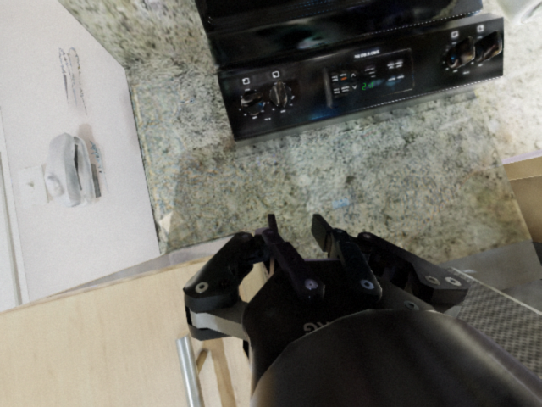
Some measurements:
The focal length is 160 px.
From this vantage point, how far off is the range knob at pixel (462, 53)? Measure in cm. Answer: 40.9
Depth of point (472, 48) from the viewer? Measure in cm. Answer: 39.6
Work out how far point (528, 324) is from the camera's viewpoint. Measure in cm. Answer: 30.4
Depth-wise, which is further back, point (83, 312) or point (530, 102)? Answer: point (530, 102)
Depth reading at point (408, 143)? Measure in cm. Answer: 49.5
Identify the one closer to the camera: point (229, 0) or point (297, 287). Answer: point (297, 287)
